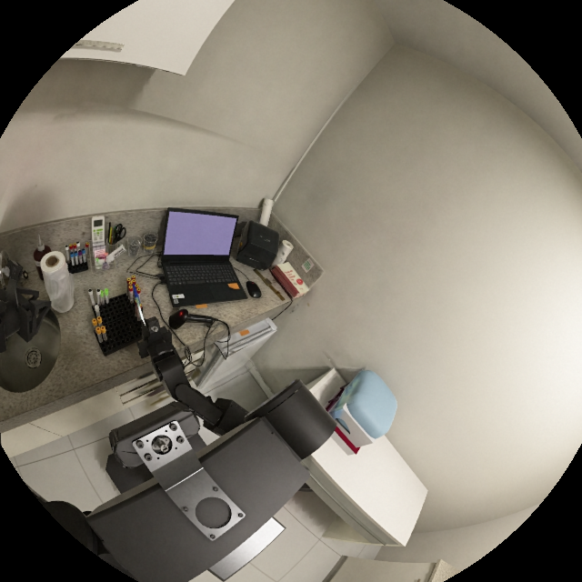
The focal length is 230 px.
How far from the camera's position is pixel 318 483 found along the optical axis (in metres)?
0.830

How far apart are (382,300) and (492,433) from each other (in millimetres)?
999

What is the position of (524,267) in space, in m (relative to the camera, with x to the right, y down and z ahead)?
(0.957, -0.095, 0.570)

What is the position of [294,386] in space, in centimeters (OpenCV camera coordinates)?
(0.5, 14.5, 32.5)

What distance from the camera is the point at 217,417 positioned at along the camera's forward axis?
50.9cm

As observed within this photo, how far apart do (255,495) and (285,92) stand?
1191 mm

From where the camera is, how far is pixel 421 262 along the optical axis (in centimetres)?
88.1

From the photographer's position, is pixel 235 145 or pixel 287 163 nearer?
pixel 235 145

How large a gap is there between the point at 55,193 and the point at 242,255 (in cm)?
92.3

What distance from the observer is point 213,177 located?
88.6 cm

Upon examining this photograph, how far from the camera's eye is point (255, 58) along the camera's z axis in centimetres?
49.1

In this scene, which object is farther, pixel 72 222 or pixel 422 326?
pixel 422 326

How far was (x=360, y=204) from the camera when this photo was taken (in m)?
1.012

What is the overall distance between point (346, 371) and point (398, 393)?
0.335 meters

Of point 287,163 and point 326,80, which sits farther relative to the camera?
point 287,163

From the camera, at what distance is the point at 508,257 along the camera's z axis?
615mm

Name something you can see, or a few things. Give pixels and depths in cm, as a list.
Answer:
- black label printer (260, 245): 110.7 cm
- black laptop (197, 233): 94.9 cm
- black barcode scanner (174, 319): 73.7 cm

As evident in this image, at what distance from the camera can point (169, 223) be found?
83.4 centimetres
